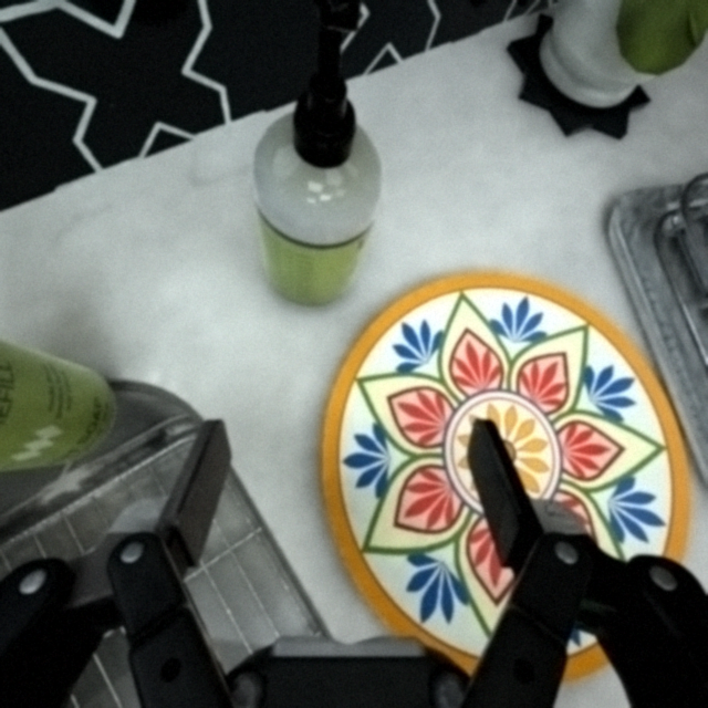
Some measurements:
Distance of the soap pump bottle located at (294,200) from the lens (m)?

The soap pump bottle located at (294,200) sits about 0.166 m away.

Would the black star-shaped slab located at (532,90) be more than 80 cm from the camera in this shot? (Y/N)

N

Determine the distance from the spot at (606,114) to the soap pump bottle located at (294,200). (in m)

Around 0.388 m, point to point.

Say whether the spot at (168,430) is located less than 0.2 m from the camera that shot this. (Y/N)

N

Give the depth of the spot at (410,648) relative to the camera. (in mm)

Approximately 72 mm.

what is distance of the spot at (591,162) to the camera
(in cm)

It's roughly 36.2 cm from the lens.

